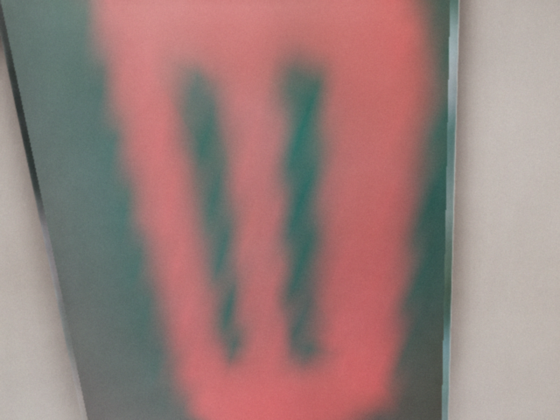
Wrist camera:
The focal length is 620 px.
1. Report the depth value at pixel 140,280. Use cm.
11.5 centimeters
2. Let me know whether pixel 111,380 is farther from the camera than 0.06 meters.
yes
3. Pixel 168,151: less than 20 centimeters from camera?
yes
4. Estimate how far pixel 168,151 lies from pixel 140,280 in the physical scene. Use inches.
1.0 inches
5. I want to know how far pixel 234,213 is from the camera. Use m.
0.110 meters
